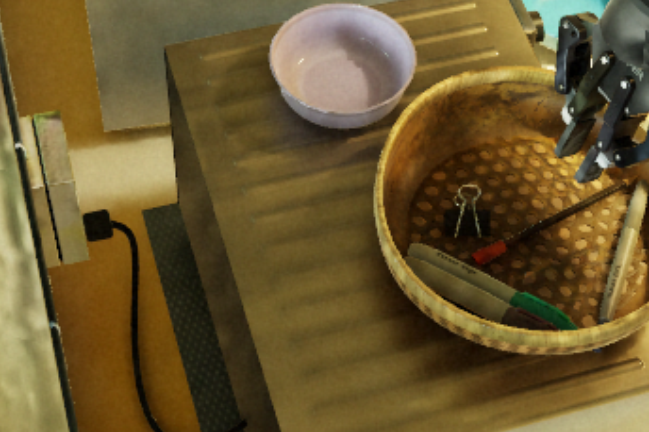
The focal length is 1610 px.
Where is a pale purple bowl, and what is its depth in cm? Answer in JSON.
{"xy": [334, 85], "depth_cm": 131.5}
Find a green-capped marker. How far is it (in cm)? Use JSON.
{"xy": [466, 272], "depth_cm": 118.4}
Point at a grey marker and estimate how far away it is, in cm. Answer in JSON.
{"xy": [610, 297], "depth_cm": 118.3}
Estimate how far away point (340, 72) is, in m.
1.32
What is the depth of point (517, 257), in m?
1.22
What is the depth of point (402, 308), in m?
1.19
